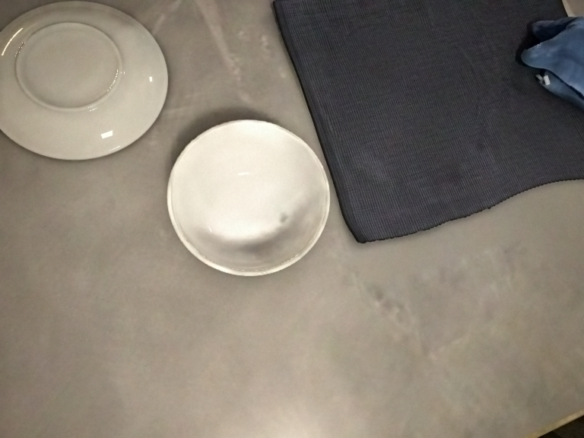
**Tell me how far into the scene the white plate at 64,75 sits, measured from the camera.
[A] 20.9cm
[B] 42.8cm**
B

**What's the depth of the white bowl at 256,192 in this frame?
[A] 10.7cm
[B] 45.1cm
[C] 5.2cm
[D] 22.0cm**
B

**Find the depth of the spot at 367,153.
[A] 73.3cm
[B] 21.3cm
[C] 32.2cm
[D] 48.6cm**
D

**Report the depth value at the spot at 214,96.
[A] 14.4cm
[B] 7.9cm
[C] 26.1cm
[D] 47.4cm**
D

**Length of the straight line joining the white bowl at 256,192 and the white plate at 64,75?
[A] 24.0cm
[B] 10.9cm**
A

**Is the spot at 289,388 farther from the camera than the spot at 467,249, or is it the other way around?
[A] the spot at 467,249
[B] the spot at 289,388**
A

